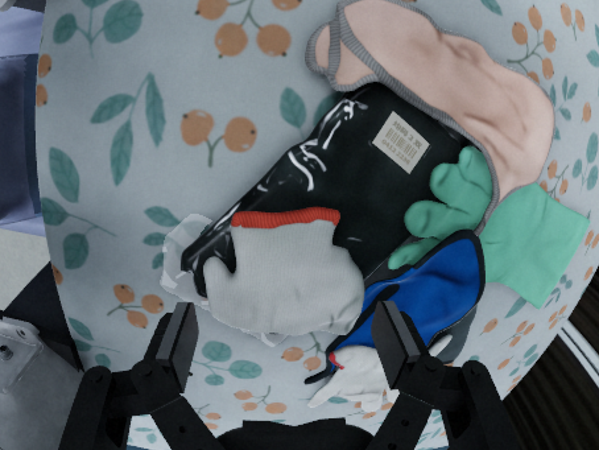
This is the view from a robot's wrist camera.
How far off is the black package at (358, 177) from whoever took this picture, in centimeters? Depth: 18.6 cm.
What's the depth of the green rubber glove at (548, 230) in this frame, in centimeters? 23.7 cm, roughly.
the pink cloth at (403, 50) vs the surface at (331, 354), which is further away It would be the surface at (331, 354).
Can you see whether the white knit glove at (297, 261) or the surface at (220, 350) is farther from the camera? It would be the surface at (220, 350).
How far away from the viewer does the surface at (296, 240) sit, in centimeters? I'd estimate 18.9 cm.
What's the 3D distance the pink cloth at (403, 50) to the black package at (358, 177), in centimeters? Just about 8.9 cm.
